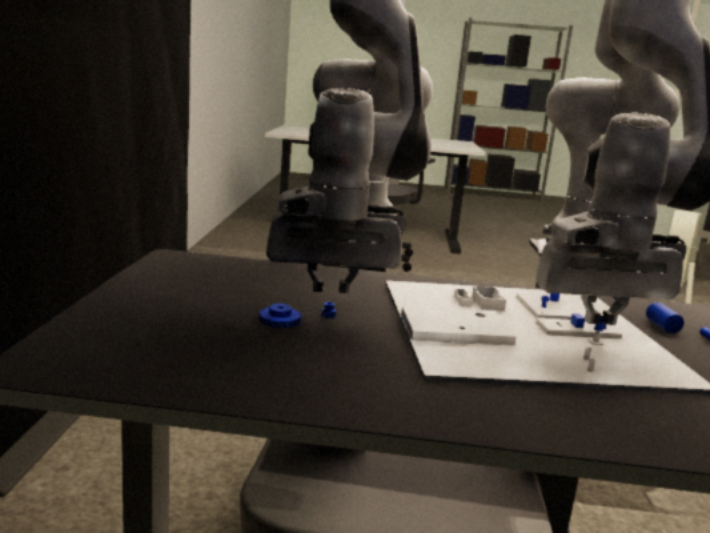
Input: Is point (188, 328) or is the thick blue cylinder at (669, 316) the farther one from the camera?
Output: The thick blue cylinder at (669, 316).
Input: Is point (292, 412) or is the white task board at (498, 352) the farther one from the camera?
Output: The white task board at (498, 352).
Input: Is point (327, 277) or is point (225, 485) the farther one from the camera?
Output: Point (225, 485).
